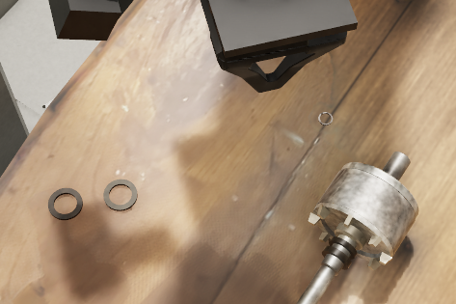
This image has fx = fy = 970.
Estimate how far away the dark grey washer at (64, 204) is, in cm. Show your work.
Physical span ≈ 2.0 cm
Edges: (48, 204), (82, 204)
Span in pixels = 82 − 48 = 34 px
Depth = focal length × physical span / span in pixels = 970 × 2.0 / 34 = 57.1 cm
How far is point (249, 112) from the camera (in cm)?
61.2
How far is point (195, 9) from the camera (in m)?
0.641
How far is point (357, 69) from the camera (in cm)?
63.4
